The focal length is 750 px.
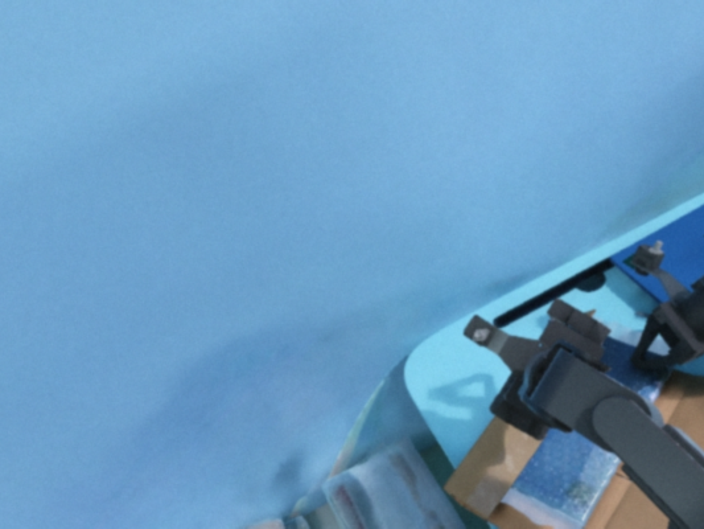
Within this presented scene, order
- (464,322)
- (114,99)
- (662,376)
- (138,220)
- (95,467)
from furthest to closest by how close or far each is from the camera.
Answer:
(464,322)
(95,467)
(662,376)
(138,220)
(114,99)

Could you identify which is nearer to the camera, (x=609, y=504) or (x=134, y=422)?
(x=609, y=504)

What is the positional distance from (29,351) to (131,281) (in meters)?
0.142

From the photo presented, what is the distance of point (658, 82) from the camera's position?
0.976 metres

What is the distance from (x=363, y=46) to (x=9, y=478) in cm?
68.8

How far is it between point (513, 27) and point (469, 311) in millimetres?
417

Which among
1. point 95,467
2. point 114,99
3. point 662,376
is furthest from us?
point 95,467

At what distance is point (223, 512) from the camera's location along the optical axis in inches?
44.90

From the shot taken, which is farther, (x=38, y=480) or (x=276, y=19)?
(x=38, y=480)

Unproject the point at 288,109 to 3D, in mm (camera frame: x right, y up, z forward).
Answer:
(-68, 166, 797)

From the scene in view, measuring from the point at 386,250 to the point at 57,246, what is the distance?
1.305ft

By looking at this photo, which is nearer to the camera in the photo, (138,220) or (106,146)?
(106,146)

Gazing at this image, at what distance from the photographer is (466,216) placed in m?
0.982

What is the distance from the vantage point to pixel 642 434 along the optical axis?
2.084ft

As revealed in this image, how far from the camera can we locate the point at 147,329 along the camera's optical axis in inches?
35.11

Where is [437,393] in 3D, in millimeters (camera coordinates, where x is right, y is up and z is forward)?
(115, -173, 1003)

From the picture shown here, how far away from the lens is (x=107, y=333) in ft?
2.866

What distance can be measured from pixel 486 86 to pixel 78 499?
0.758 metres

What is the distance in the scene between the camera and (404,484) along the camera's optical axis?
1086 mm

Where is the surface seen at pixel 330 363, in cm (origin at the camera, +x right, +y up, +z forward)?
(-3.0, -13.8, 104.3)

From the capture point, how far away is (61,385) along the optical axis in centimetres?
89.0

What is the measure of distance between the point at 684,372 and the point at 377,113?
0.494m

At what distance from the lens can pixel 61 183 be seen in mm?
749
